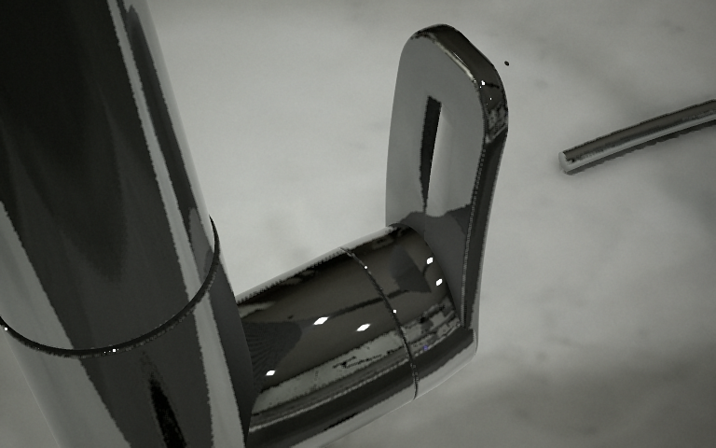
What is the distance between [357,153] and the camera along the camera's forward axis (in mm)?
373

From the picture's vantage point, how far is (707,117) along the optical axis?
1.207 ft

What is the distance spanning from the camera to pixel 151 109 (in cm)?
16.0

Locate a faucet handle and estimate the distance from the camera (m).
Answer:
(442,329), 0.234 m

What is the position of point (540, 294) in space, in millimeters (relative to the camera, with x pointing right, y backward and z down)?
(53, -331, 20)

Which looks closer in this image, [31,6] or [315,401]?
[31,6]

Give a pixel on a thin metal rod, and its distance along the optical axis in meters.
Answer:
(683, 117), 0.366 meters

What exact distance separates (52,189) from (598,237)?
22.0 centimetres

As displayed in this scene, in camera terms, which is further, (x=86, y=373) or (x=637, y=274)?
(x=637, y=274)

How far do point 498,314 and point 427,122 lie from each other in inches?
4.73

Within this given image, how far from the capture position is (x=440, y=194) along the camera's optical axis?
223mm

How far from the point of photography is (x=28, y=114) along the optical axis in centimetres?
14.5

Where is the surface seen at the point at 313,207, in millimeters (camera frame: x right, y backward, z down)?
(-14, -359, -5)

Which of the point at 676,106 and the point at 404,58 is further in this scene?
the point at 676,106

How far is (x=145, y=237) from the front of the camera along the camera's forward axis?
0.557 ft

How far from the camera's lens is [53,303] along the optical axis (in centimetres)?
17.2

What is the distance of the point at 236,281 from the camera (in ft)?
1.12

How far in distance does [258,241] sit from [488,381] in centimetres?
8.6

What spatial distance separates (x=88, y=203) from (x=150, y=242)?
0.048ft
